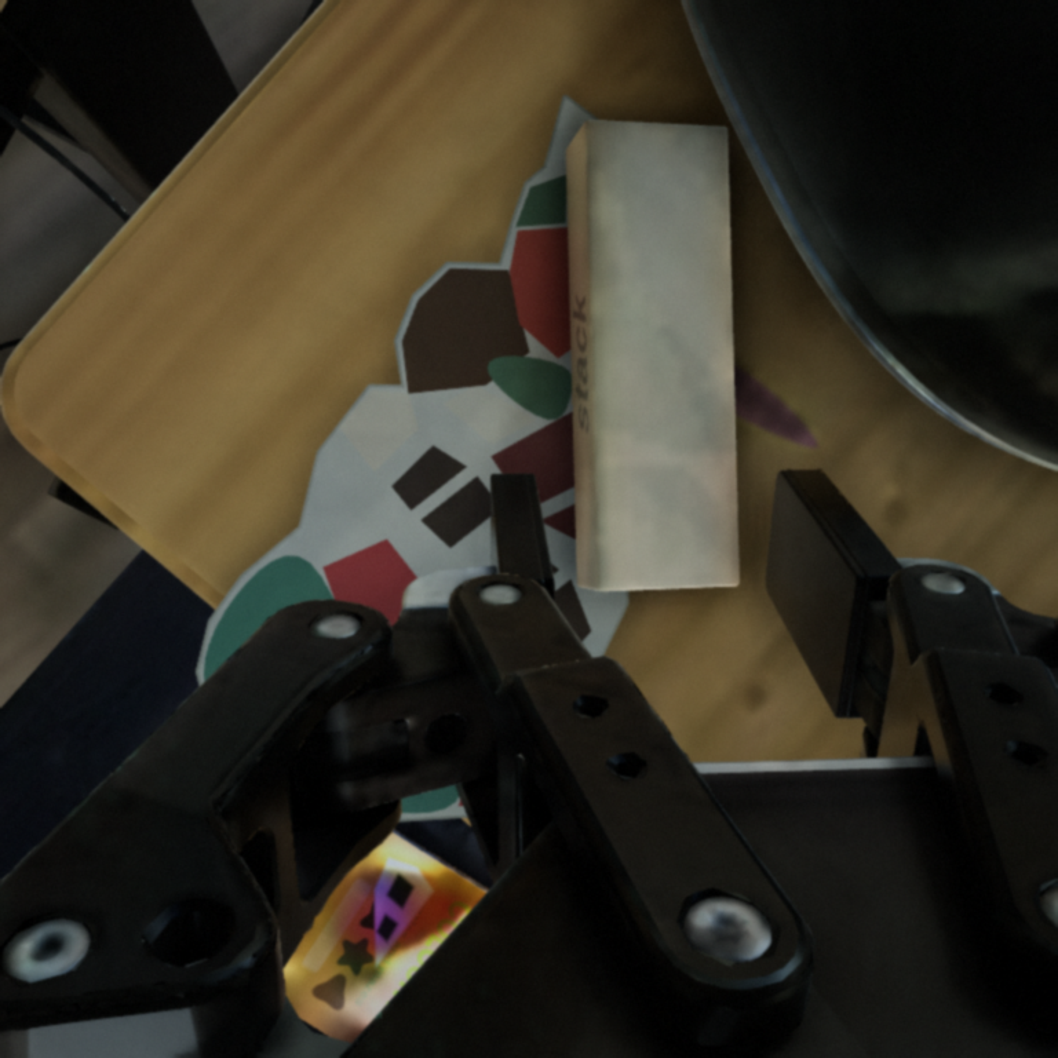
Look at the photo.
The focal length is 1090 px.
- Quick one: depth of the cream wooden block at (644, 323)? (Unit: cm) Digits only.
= 17
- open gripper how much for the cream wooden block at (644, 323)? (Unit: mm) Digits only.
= 26
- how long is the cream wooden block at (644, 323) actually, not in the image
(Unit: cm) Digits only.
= 7
